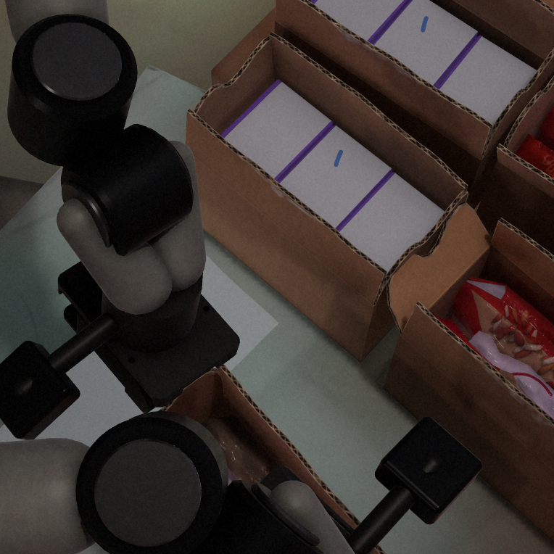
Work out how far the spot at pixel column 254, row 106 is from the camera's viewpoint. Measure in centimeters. ~103.3 cm
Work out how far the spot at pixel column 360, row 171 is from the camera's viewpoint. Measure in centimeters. ~101.3 cm
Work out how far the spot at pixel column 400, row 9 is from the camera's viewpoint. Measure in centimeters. ~103.1 cm
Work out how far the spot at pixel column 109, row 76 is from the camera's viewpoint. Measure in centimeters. ~64.8 cm
